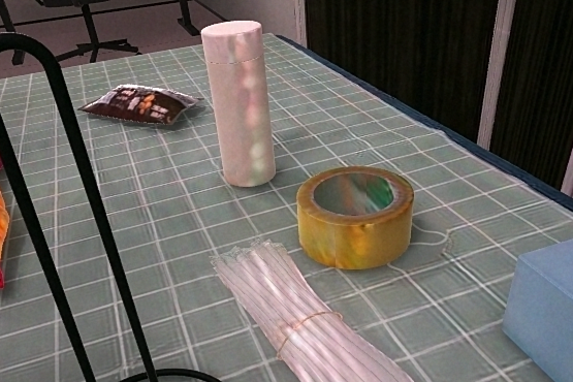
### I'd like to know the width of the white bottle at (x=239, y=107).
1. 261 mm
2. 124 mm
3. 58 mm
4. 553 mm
3

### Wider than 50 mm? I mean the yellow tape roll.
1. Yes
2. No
1

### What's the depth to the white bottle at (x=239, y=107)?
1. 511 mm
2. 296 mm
1

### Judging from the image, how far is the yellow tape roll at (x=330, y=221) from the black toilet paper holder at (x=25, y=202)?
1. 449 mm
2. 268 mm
2

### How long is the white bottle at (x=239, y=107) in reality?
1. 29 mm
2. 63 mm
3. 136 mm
3

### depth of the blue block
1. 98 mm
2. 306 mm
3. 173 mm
2

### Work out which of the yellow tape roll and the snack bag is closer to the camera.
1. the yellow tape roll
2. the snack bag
1

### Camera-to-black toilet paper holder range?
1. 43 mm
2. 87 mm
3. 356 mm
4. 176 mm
4

